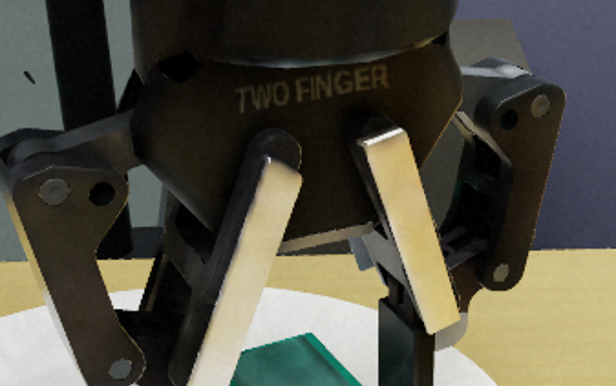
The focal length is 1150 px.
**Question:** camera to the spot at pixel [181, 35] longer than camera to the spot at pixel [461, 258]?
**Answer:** Nope

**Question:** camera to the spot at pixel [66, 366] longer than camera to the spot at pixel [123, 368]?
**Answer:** Yep

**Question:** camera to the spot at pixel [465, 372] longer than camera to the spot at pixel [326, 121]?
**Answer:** Yep

